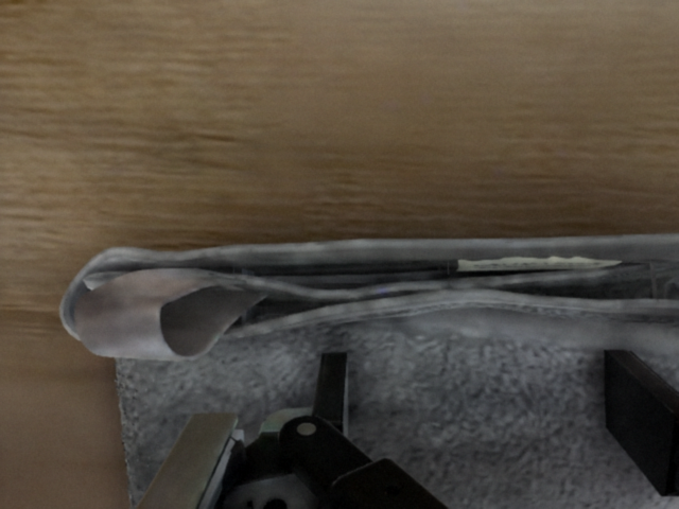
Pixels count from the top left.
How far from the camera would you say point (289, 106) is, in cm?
15.6cm, roughly.
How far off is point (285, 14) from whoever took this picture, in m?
Roughly 0.150m.
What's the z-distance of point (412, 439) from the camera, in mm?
Estimated at 160mm.
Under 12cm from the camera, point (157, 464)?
No
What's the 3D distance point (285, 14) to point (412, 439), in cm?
Somewhere around 12.4cm.
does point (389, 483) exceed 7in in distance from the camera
No
